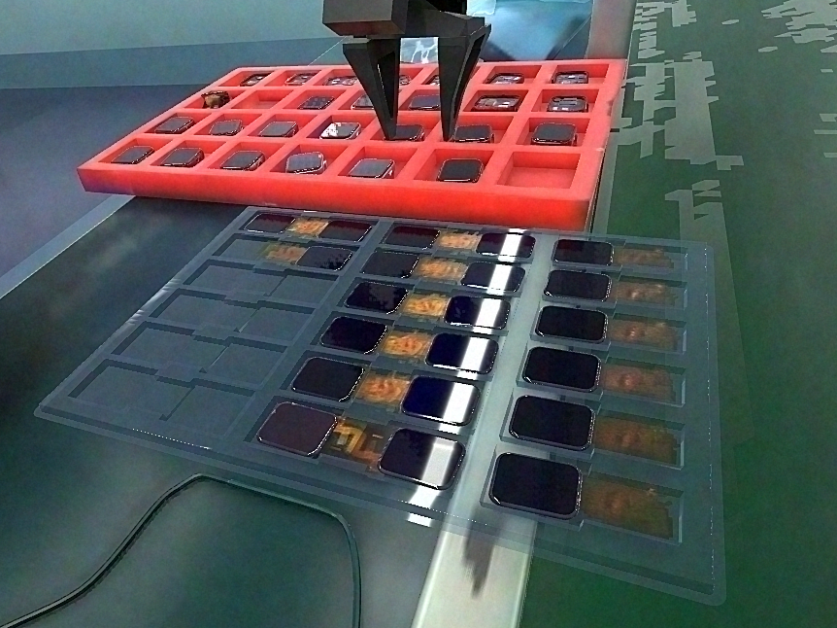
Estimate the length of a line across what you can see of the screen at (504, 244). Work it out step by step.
Physical size: about 4.0 cm
Edges: (478, 242), (533, 247)
Apparent size = sqrt((533 - 478)^2 + (247 - 242)^2) = 55 px
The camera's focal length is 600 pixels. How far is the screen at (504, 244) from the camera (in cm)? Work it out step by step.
Distance from the camera = focal length * physical size / apparent size = 600 * 4.0 / 55 = 43.6 cm
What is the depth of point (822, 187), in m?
0.467
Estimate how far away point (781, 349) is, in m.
0.343
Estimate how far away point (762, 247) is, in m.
0.419
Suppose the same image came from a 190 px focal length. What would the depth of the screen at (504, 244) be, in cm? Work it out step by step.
Distance from the camera = focal length * physical size / apparent size = 190 * 4.0 / 55 = 13.8 cm
